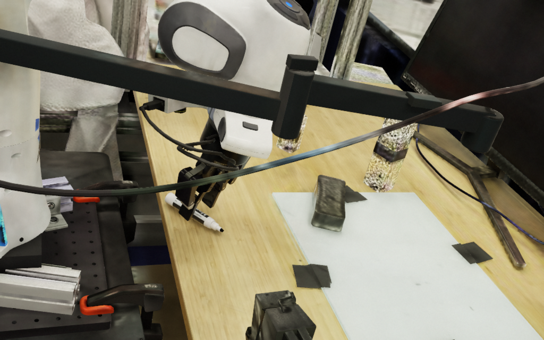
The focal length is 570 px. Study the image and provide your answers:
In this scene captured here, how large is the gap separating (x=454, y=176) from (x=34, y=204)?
0.851 meters

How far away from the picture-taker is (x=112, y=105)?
4.695 ft

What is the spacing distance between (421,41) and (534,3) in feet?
1.087

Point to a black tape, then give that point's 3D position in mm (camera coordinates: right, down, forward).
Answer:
[322,274], at (74, 154, 833)

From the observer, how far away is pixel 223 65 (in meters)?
0.682

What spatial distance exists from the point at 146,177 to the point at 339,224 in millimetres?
1259

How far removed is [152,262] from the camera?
65.88 inches

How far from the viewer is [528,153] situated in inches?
42.54

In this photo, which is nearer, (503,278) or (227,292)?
(227,292)

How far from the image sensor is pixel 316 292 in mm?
804

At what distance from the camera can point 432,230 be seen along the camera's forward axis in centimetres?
100.3

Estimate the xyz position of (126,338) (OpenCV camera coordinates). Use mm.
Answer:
(-185, 215, 723)

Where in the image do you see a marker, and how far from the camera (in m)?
(203, 220), 0.872 m

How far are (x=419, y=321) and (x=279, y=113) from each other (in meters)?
0.468

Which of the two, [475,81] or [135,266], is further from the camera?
[135,266]

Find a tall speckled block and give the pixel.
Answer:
(379, 168)

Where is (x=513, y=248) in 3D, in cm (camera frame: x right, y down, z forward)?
(42.3, 13.7, 99.2)

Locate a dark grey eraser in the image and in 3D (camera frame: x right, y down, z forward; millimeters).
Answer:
[335, 208], at (106, 64, 943)

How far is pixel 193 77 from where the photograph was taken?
0.447 m

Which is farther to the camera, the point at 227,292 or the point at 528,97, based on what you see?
the point at 528,97

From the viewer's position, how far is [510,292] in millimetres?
902
